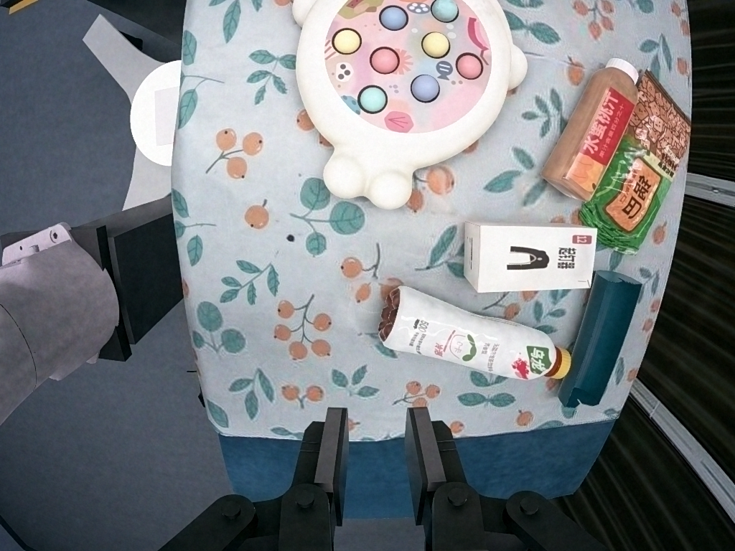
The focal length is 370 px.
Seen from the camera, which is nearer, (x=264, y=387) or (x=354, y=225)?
(x=354, y=225)

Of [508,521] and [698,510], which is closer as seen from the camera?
[508,521]

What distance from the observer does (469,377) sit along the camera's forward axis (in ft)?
1.393

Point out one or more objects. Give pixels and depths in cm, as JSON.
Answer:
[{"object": "white drink bottle", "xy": [474, 344], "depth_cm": 34.3}, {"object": "white box", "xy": [506, 252], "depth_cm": 31.3}, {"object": "dark teal case", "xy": [619, 291], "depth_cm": 38.1}, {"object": "brown drink bottle", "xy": [576, 148], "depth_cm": 29.7}]

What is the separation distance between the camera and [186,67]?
0.991 ft

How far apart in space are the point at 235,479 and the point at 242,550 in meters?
0.506

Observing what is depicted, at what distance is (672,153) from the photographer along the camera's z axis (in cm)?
30.6

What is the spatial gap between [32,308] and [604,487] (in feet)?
3.222

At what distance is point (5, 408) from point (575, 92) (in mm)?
627

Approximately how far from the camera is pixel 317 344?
1.324ft

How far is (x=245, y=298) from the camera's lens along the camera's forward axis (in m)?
0.382

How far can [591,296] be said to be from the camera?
37.5 cm

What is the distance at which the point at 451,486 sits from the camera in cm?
8.6

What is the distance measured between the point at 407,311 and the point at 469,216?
0.117m

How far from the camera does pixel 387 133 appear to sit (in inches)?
11.32

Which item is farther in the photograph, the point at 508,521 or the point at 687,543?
the point at 687,543

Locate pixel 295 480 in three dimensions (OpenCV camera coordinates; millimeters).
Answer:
(-21, 58, 93)

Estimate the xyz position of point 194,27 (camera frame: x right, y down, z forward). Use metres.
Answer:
(-0.174, -0.249, 0.287)
